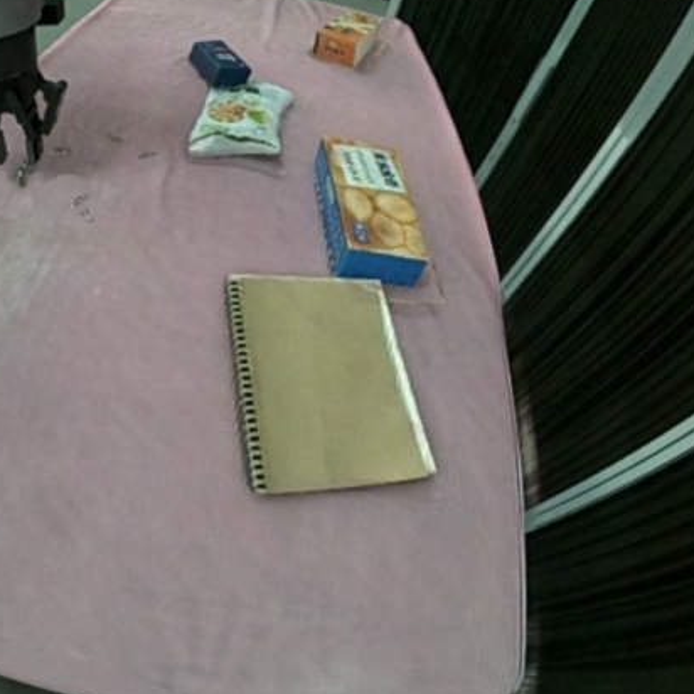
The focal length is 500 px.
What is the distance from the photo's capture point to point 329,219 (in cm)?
54.9

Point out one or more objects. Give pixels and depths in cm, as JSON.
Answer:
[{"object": "orange yellow snack box", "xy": [334, 37], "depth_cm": 80.3}, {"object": "brown spiral notebook", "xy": [339, 351], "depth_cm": 45.7}, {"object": "dark blue box", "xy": [218, 56], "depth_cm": 64.7}, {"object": "white green snack bag", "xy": [258, 101], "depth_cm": 62.4}, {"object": "blue orange biscuit box", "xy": [361, 194], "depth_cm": 53.6}]

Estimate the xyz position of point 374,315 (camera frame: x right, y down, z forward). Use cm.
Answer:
(2.8, -3.1, 49.3)

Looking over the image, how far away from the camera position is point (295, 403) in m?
0.41

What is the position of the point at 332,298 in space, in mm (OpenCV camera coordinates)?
(-14, -47, 489)

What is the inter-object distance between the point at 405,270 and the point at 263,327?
0.17 meters

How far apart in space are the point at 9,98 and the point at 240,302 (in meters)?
0.32

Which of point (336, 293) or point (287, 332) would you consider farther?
point (336, 293)

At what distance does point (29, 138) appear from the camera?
16.57 inches

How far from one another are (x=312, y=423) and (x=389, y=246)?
20.2 cm

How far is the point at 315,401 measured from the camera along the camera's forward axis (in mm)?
420

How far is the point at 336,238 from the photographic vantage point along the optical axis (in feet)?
1.71

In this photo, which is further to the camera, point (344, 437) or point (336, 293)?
point (336, 293)

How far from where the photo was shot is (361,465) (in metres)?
0.40

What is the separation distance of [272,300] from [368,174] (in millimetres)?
211

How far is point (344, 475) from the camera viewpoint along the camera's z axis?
1.278 feet

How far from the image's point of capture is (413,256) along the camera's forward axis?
19.83 inches
